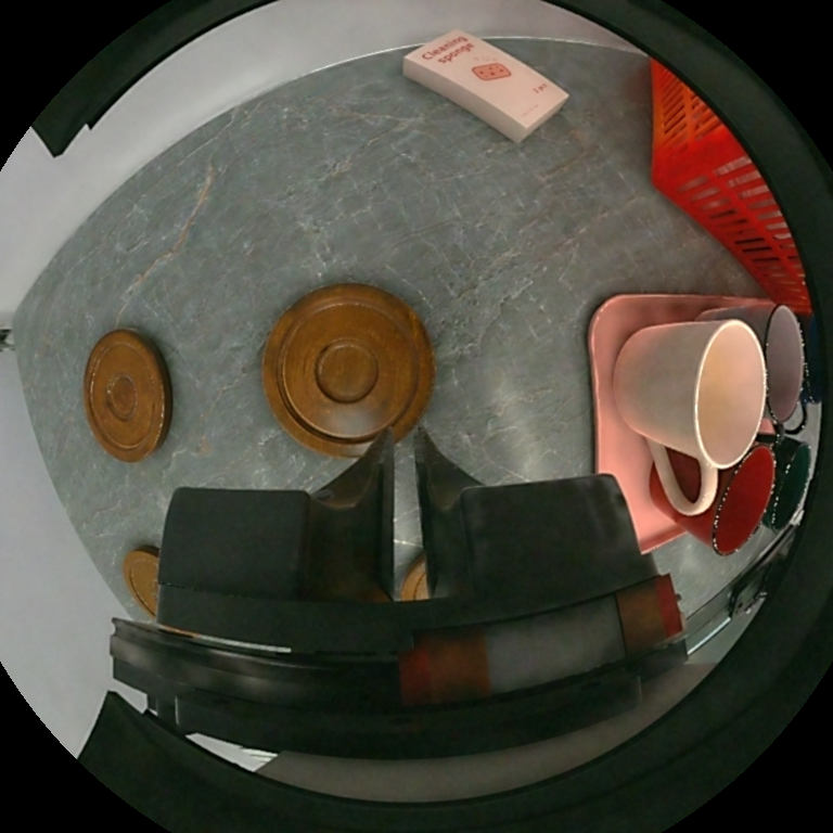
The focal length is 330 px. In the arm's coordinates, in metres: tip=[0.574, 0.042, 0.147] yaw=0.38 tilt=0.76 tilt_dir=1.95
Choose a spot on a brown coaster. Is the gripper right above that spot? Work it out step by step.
Brown coaster: at (375, 344)
Going straight down, the gripper lands at: (399, 403)
Gap right in the picture ≈ -0.012 m
Gap up in the picture ≈ 0.037 m
Picture right, in the arm's axes = (cos(yaw), sin(yaw)) = (cos(0.38), sin(0.38)) = (0.929, 0.371)
Picture up, in the arm's axes = (-sin(yaw), cos(yaw)) = (-0.371, 0.929)
Move = gap right × picture right + gap up × picture up = -0.012 × (0.929, 0.371) + 0.037 × (-0.371, 0.929) = (-0.025, 0.030) m
New position = tip + move = (0.574, 0.042) + (-0.025, 0.030) = (0.549, 0.072) m
Length of the move = √((-0.025)² + 0.030²) = 0.039 m
Lined up (within 0.02 m)? 0.039 ≥ 0.02, so no
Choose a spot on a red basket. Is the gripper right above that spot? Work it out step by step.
Red basket: at (662, 168)
Going straight down, the gripper lands at: (399, 403)
Gap right in the picture ≈ 0.228 m
Gap up in the picture ≈ 0.187 m
Picture right, in the arm's axes = (cos(yaw), sin(yaw)) = (cos(0.38), sin(0.38)) = (0.929, 0.371)
Picture up, in the arm's axes = (-sin(yaw), cos(yaw)) = (-0.371, 0.929)
Move = gap right × picture right + gap up × picture up = 0.228 × (0.929, 0.371) + 0.187 × (-0.371, 0.929) = (0.142, 0.258) m
New position = tip + move = (0.574, 0.042) + (0.142, 0.258) = (0.716, 0.300) m
Length of the move = √(0.142² + 0.258²) = 0.294 m
Lined up (within 0.02 m)? 0.294 ≥ 0.02, so no
